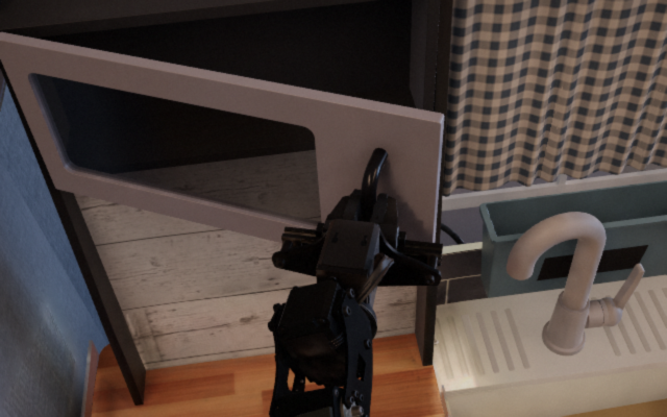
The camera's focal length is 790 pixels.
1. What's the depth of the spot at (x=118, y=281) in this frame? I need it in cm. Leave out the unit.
81.8
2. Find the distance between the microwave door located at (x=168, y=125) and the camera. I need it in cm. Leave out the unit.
56.4
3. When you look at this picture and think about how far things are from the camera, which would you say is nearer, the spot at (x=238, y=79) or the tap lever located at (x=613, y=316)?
spot at (x=238, y=79)
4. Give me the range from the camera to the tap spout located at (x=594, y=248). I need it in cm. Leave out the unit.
80.5
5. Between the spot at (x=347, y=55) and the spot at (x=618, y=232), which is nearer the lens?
spot at (x=347, y=55)
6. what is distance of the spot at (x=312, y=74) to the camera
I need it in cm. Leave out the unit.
69.7
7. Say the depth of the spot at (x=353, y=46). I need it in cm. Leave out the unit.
68.2
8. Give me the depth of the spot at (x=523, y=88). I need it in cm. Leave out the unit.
73.2
